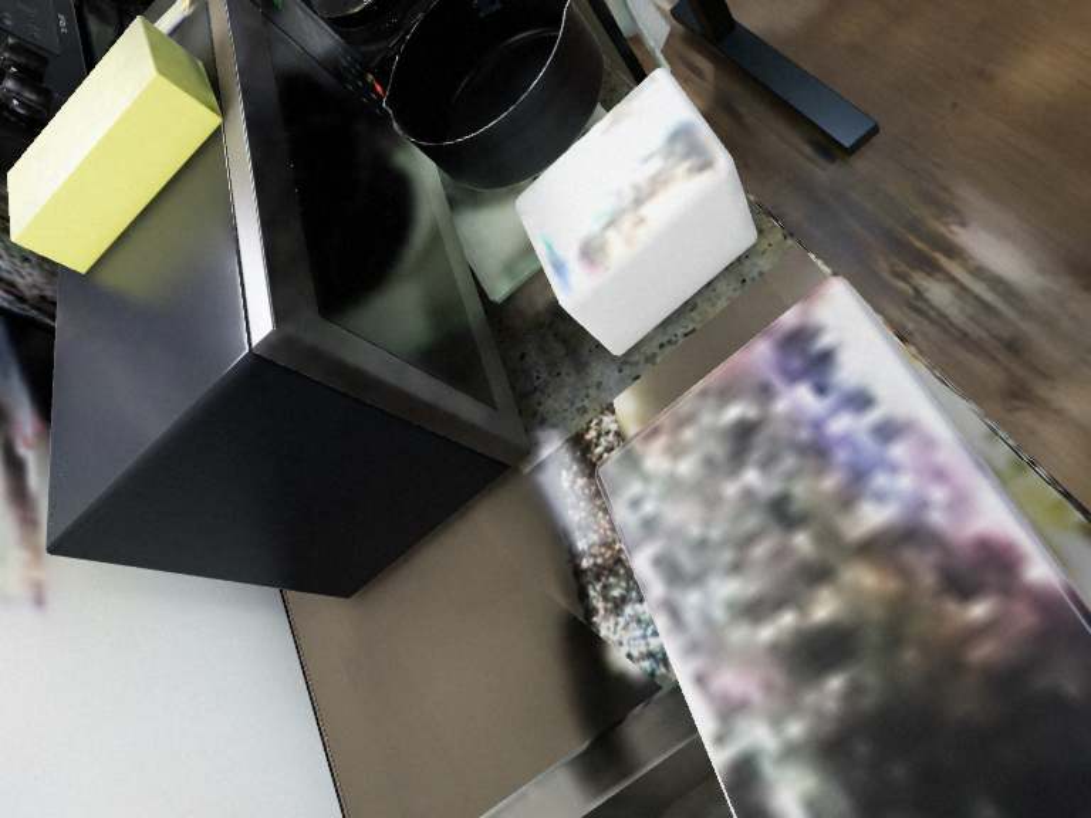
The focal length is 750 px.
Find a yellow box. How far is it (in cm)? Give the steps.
Position in the image: (162, 111)
Edge pixels: (30, 249), (191, 54)
Apparent size = √((191 − 30)² + (249 − 54)²) = 253 px
Real size ≈ 19.1 cm
Distance = focal length × real size / apparent size = 750 × 19.1 / 253 = 56.6 cm
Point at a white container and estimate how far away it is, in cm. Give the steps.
Position in the image: (638, 217)
Edge pixels: (551, 286), (721, 142)
Apparent size = √((721 − 551)² + (286 − 142)²) = 223 px
Real size ≈ 16.3 cm
Distance = focal length × real size / apparent size = 750 × 16.3 / 223 = 54.8 cm
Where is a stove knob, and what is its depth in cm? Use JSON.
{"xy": [23, 94], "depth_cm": 81.2}
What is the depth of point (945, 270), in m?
1.378
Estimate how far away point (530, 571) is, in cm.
63.1
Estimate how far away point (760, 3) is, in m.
1.805
